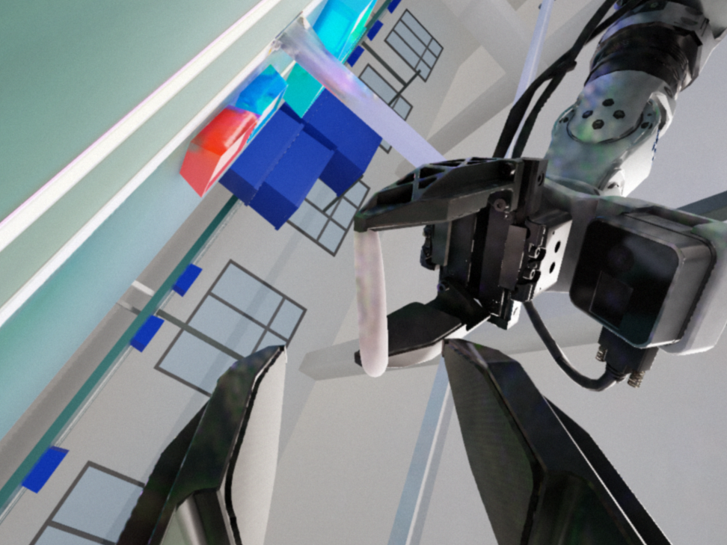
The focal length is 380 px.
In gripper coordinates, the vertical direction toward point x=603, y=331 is down.
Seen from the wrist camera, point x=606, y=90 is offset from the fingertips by 0.159 metres right.
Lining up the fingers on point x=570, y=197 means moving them 0.096 metres right and 0.027 metres up.
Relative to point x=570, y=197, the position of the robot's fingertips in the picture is lower.
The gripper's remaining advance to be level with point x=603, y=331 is 0.053 metres.
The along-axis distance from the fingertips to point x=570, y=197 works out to 0.078 metres.
